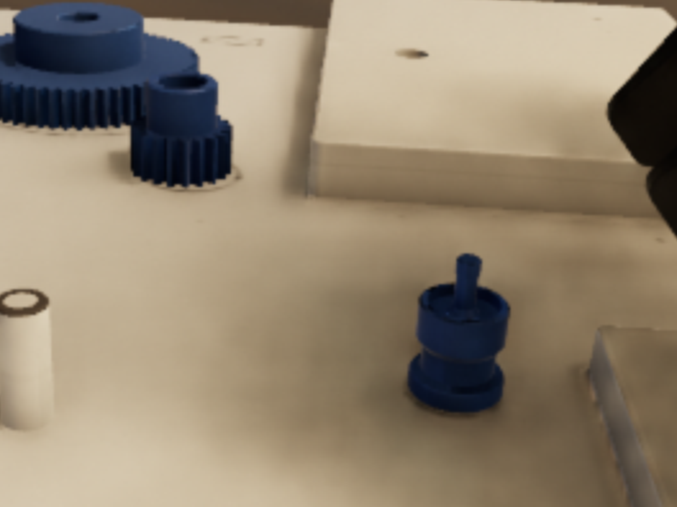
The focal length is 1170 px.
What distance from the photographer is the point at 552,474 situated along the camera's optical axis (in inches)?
6.43

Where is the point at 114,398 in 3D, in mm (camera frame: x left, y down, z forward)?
(33, 22, 174)

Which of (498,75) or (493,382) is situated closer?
(493,382)

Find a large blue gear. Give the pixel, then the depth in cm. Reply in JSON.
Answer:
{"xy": [24, 67], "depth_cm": 29.2}

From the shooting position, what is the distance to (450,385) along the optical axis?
6.92 inches

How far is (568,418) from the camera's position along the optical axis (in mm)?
177

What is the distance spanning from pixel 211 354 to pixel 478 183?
0.083 m

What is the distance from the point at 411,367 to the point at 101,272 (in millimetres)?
64

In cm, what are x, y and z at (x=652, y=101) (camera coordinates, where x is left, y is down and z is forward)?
(-4.5, -2.2, 16.9)

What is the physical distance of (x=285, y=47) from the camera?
36.2 cm

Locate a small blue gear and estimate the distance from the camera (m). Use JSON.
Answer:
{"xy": [193, 124], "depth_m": 0.249}

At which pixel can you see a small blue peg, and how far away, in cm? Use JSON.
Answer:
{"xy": [465, 318], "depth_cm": 17.4}

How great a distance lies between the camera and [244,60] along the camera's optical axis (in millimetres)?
346

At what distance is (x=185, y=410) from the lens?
0.564 ft

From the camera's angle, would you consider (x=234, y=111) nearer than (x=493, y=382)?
No

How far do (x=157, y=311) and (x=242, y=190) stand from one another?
0.058 meters

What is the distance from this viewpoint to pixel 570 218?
0.248 m

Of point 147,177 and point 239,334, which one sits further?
point 147,177

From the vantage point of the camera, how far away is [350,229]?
237 mm

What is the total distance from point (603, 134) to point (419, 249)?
56mm
